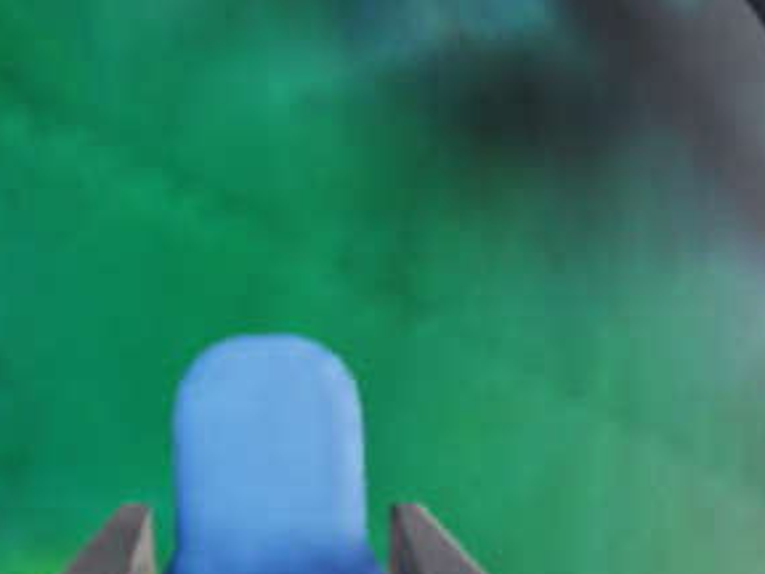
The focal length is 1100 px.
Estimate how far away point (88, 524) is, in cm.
26.0
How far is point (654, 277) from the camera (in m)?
0.527
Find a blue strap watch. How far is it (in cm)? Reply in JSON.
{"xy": [243, 471], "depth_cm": 10.6}
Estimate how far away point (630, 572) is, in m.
0.486
